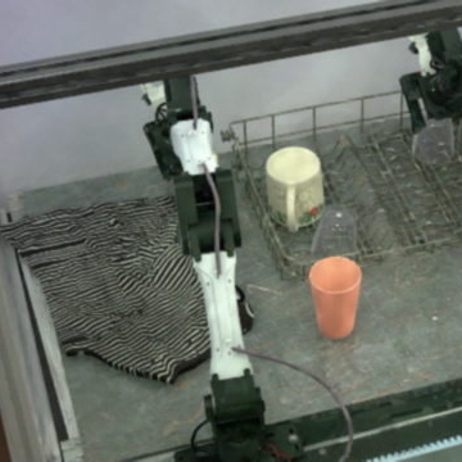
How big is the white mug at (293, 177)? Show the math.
Actual size: about 15.0 cm
Endpoints: (291, 147), (298, 226)
Size in pixels = sqrt((298 - 291)^2 + (226 - 147)^2) = 79 px
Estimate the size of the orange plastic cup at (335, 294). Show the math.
Actual size: about 14.5 cm
Endpoints: (335, 256), (335, 338)
Size in pixels = 338 - 256 = 82 px
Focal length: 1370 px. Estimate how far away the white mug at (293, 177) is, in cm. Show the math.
Depth = focal length * actual size / size in pixels = 1370 * 15.0 / 79 = 260.1 cm
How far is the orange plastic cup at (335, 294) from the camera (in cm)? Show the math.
Depth = focal length * actual size / size in pixels = 1370 * 14.5 / 82 = 242.3 cm
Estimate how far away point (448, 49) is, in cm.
248.0
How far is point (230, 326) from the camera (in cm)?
211.2
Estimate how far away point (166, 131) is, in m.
2.29
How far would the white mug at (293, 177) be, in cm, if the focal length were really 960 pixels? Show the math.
Depth = focal length * actual size / size in pixels = 960 * 15.0 / 79 = 182.3 cm
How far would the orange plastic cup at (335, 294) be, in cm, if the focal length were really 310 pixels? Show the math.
Depth = focal length * actual size / size in pixels = 310 * 14.5 / 82 = 54.8 cm
